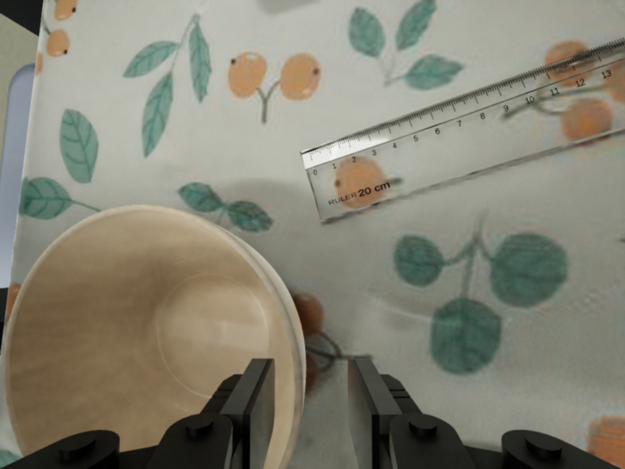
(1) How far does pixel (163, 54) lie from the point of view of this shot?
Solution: 18 cm
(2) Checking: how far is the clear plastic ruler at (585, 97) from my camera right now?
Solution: 13 cm
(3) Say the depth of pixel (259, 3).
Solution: 17 cm
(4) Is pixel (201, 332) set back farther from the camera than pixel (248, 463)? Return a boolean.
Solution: true
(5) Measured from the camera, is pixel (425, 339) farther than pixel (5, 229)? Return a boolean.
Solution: false
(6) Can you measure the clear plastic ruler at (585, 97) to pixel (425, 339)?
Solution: 12 cm
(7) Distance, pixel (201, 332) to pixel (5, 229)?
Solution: 83 cm
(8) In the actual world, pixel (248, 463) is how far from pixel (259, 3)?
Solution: 20 cm
